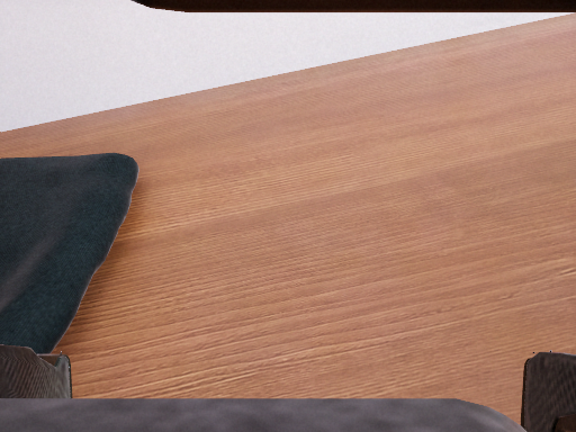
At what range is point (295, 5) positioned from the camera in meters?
0.03

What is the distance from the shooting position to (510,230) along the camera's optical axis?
1.020ft

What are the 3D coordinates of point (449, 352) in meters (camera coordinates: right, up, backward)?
(0.063, -0.053, -0.260)

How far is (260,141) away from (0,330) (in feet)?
0.62

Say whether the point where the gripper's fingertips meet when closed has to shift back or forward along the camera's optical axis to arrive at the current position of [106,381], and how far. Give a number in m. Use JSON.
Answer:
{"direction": "forward", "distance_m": 0.159}

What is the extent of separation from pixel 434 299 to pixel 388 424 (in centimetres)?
26.2

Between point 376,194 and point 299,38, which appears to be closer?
point 376,194

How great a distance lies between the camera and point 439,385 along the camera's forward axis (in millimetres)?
249

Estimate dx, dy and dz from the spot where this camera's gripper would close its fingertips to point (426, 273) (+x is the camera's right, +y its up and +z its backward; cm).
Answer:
(6.0, 0.4, -18.5)

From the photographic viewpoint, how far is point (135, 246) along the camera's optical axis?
33.4 centimetres

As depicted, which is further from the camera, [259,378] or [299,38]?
[299,38]

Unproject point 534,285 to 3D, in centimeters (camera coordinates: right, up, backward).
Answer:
(10.5, -2.9, -28.2)

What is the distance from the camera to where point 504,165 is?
350mm

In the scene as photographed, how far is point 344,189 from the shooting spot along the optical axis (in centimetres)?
35.0

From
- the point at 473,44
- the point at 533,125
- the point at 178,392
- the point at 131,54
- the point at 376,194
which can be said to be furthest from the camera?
the point at 473,44

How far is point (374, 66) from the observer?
45.5 centimetres

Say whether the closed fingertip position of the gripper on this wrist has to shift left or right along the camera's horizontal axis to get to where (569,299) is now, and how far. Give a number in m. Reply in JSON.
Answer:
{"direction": "right", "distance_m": 0.114}

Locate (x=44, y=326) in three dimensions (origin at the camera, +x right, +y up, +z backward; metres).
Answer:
(-0.099, -0.045, -0.272)

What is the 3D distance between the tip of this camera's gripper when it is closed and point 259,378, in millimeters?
156

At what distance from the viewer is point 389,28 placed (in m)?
0.46

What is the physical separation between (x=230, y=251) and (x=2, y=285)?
0.337 ft

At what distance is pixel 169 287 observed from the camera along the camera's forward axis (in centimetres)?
30.8

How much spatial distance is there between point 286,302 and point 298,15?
227 millimetres

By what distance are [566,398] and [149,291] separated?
0.784 feet

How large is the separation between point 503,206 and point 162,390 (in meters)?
0.18

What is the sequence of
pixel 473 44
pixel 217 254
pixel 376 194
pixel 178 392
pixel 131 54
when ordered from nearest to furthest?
pixel 178 392
pixel 217 254
pixel 376 194
pixel 131 54
pixel 473 44
